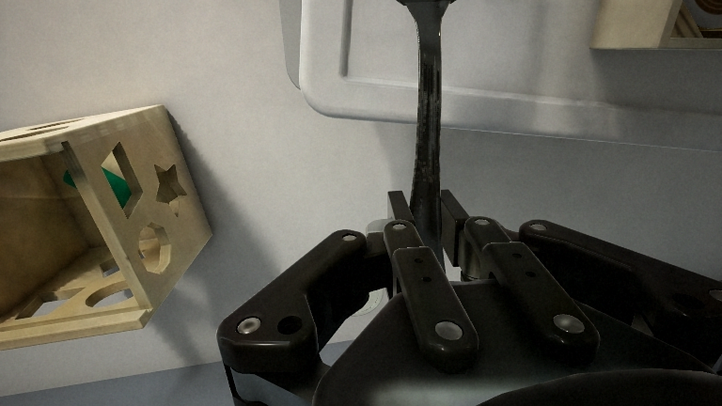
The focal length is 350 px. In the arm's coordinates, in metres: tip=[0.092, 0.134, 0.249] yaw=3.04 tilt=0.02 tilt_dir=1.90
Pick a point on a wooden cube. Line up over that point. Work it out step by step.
Wooden cube: pixel (66, 223)
Where the gripper would land: (380, 133)
Offset right in the picture: about -0.320 m
Offset up in the picture: about -0.071 m
Picture right, in the arm's axes = (cos(yaw), sin(yaw)) = (cos(3.04), sin(3.04)) = (-0.995, 0.101)
Picture up, in the arm's axes = (-sin(yaw), cos(yaw)) = (-0.101, -0.995)
Move = offset right * picture right + offset up * picture up = -0.320 * (-0.995, 0.101) + (-0.071) * (-0.101, -0.995) = (0.326, 0.038) m
New position = tip + move = (0.092, 0.134) + (0.326, 0.038) = (0.418, 0.172) m
Length of the move = sqrt(0.326^2 + 0.038^2) = 0.328 m
Already lined up (within 0.02 m)? 0.328 >= 0.02, so no
